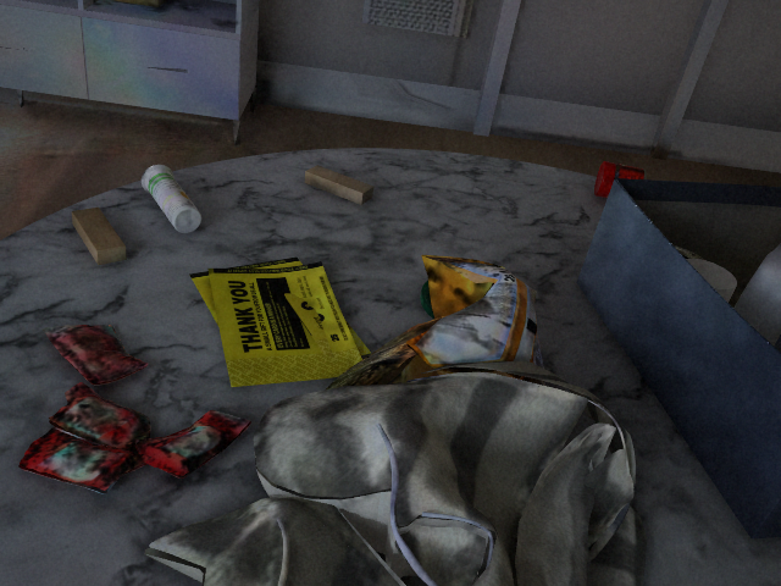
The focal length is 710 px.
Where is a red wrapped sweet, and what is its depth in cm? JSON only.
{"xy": [50, 452], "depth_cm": 43.3}
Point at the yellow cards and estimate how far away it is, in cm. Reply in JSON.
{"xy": [262, 357], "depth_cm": 54.7}
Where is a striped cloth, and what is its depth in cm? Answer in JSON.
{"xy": [498, 430], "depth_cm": 45.4}
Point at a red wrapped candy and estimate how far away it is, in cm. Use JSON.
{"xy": [99, 343], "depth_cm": 52.3}
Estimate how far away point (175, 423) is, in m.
0.481
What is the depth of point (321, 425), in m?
0.426
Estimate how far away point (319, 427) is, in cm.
42.5
